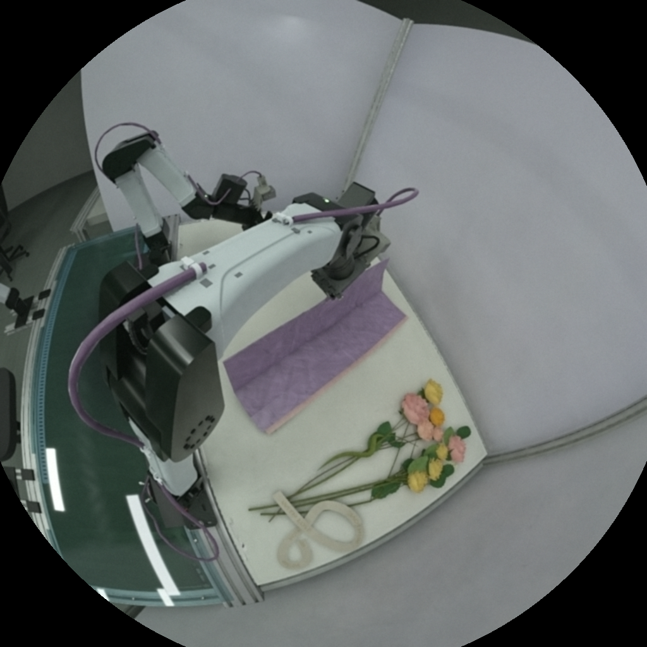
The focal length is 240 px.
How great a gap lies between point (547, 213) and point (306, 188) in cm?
90.3

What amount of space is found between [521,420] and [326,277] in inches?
25.10

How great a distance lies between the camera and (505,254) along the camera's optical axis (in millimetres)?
462

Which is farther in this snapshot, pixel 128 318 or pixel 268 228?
pixel 268 228

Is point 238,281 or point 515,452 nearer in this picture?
point 238,281

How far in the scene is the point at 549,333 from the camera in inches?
15.21

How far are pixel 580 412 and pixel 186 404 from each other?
28.19 inches

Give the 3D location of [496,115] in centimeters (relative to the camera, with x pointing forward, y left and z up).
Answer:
(32.7, -43.0, 51.4)

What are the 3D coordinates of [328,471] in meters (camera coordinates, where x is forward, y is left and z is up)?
(0.459, -0.010, -0.322)

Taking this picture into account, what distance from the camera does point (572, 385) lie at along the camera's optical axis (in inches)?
12.97

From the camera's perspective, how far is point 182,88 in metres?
0.396

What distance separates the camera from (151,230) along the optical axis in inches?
19.11

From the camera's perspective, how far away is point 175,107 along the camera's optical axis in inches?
17.41

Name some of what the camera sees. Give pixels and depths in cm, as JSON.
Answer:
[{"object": "flower spray", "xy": [411, 404], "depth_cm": 53.8}, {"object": "purple wrapping paper", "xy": [290, 376], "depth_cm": 54.9}, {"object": "cream ribbon", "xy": [307, 556], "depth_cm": 33.6}]

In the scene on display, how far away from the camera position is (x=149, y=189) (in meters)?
0.638

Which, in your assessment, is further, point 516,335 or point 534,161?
point 516,335

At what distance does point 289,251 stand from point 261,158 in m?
0.829

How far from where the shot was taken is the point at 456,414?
0.603 meters
